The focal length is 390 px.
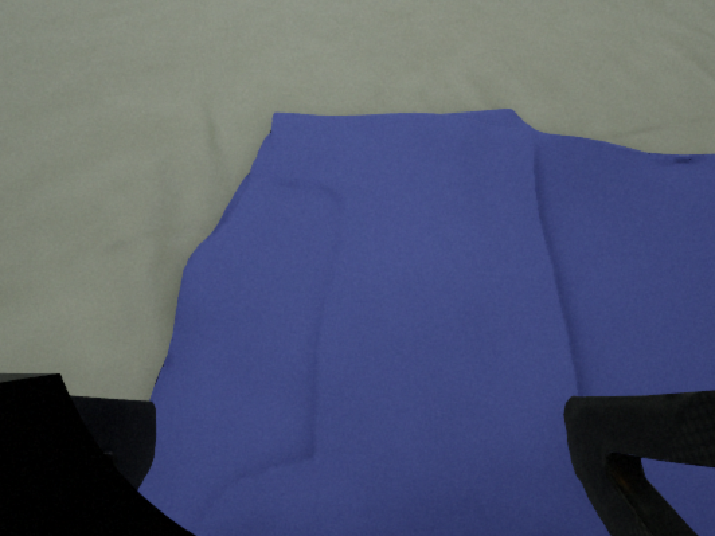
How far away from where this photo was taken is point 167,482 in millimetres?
130

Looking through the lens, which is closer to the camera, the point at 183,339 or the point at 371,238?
the point at 183,339

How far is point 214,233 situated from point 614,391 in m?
0.197

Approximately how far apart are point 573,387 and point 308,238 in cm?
13.0

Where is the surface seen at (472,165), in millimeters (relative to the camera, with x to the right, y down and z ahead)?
(68, -61, 228)

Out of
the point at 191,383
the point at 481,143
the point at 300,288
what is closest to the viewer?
the point at 191,383

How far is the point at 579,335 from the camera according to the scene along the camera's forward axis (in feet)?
0.556

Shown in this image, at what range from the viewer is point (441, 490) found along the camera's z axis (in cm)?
12.5

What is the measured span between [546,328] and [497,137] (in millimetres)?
137

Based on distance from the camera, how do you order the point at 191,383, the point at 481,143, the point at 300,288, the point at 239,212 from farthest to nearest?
the point at 481,143
the point at 239,212
the point at 300,288
the point at 191,383

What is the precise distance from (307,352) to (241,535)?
0.203 ft

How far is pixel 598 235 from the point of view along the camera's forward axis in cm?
20.6

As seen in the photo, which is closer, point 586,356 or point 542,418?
point 542,418

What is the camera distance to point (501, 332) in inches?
6.33

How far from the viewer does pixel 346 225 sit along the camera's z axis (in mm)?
197

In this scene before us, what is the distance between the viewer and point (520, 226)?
0.655 ft

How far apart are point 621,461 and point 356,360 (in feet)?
0.306

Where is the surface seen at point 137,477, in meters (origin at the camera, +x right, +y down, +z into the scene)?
(-0.046, 0.044, 0.082)

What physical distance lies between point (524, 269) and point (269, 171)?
0.150 meters

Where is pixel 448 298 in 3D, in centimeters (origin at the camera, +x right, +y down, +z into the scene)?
(4.0, 1.3, 17.0)

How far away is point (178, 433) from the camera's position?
0.461 ft

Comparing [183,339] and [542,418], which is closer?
[542,418]

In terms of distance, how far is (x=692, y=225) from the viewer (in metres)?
0.211
